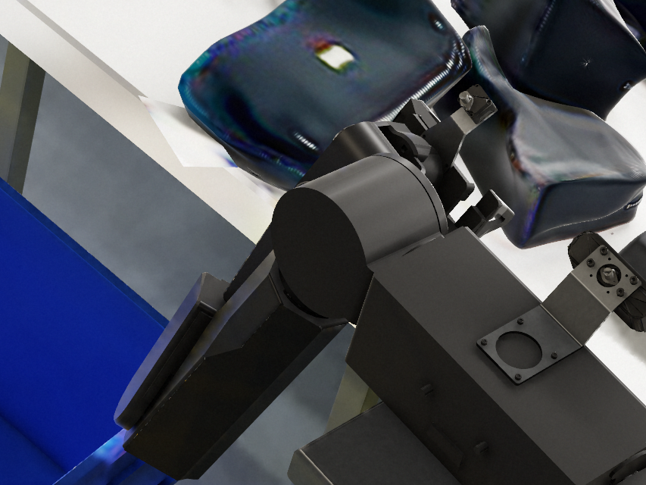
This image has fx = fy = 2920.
Question: Tell me the distance from the camera to the point at x=278, y=20.
[A] 19.9 feet [B] 5.9 feet [C] 10.8 feet [D] 3.2 feet
Answer: [C]

Question: Which is farther away in this picture, the point at x=208, y=428 or the point at x=20, y=96?
[A] the point at x=20, y=96 [B] the point at x=208, y=428
Answer: [A]

Question: how far away is the point at x=517, y=51 from the camera in this shot
[A] 5.7 feet [B] 10.8 feet
Answer: [B]

Question: Based on this photo, what's the distance between the point at x=358, y=397 and the point at x=208, y=428?
[A] 4.7 feet [B] 1.7 feet [C] 2.8 feet
Answer: [C]

Question: Is the point at x=96, y=406 at a shallower depth than the point at x=376, y=112?
[A] Yes [B] No
Answer: [B]

Question: Find the distance between the point at x=358, y=397 and the camera.
[A] 11.8 feet [B] 43.8 feet [C] 6.1 feet [D] 22.7 feet
Answer: [A]

Question: In the actual world, the point at x=376, y=112 is how far from the point at x=96, y=406?
[A] 2.5 feet [B] 1.7 feet [C] 1.2 feet
Answer: [A]

